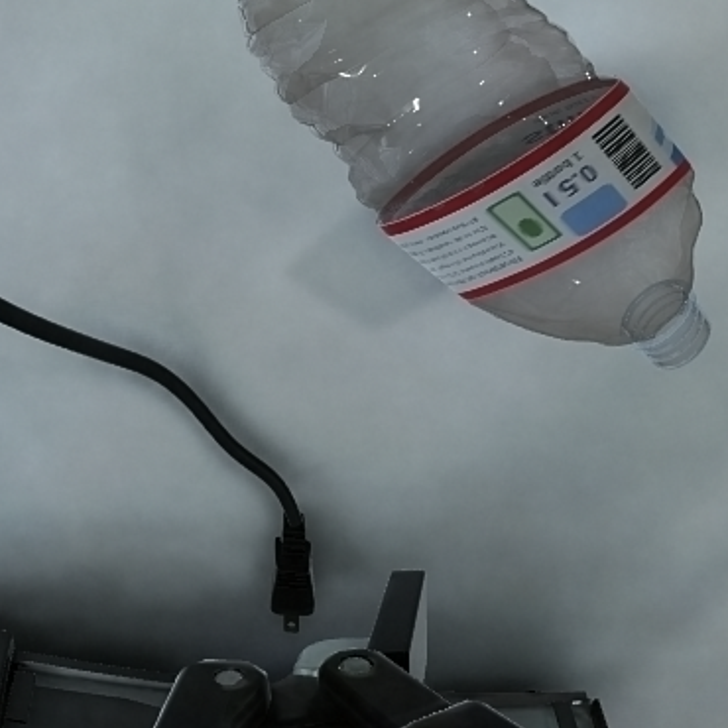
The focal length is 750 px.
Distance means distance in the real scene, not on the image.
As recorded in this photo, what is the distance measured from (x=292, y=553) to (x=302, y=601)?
2.2cm

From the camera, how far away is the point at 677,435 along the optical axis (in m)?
0.299

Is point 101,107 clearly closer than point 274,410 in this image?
Yes

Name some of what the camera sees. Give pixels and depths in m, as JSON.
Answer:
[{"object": "crushed water bottle", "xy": [583, 252], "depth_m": 0.204}, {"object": "black power cord", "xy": [294, 546], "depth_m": 0.289}]

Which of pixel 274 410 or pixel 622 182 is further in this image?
pixel 274 410

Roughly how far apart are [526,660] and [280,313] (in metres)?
0.228

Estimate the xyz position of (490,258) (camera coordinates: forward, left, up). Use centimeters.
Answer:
(20.6, -3.5, 3.0)

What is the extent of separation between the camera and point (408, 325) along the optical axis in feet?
0.869

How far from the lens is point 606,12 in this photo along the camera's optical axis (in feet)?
0.707

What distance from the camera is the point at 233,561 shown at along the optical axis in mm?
310

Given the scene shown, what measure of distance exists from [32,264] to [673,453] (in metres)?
0.268

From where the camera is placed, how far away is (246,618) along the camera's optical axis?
327 mm

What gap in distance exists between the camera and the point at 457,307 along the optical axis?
0.863 ft

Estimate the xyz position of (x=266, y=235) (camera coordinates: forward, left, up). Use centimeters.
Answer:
(24.5, 3.3, 4.2)

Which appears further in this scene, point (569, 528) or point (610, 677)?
point (610, 677)

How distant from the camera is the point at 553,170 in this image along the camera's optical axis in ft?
0.619

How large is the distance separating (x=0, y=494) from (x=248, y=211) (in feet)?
0.523

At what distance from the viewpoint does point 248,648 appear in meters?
0.337
